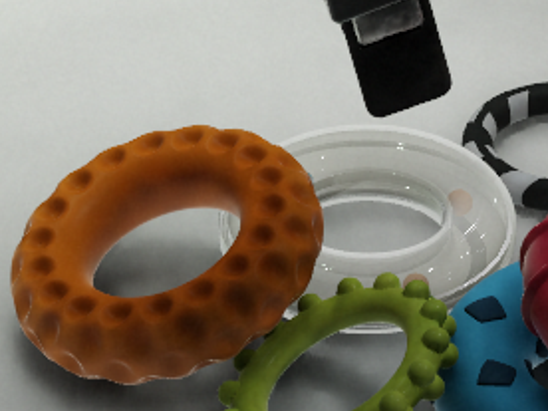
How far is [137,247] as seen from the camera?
1073 mm

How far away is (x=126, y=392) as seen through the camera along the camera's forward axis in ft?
3.343

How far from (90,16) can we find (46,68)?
3.2 centimetres

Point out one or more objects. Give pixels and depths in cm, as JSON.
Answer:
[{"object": "light green ring", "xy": [386, 308], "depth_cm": 100.0}, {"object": "orange ring", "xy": [80, 239], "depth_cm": 103.7}]

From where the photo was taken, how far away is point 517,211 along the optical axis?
108.6 centimetres

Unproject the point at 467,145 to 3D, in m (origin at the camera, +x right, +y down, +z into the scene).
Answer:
(0.057, -0.017, 1.099)

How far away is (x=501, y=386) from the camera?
97.3 centimetres

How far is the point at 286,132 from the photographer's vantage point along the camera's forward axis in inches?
44.10

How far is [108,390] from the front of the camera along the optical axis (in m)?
1.020

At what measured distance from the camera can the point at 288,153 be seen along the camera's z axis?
3.401 feet

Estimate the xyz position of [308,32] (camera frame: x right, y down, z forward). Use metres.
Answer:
(0.011, -0.053, 1.165)

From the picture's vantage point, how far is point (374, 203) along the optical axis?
109.0 centimetres
